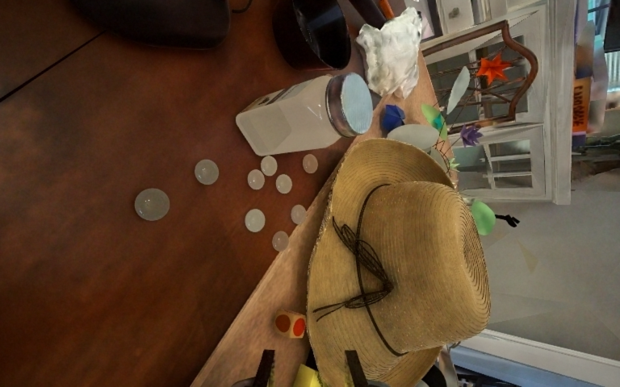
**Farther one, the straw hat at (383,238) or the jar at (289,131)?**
the straw hat

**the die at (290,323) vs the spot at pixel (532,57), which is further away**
the spot at pixel (532,57)

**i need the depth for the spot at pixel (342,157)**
372 mm

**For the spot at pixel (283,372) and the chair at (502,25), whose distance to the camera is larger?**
the chair at (502,25)

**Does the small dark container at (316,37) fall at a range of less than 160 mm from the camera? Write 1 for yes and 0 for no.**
0

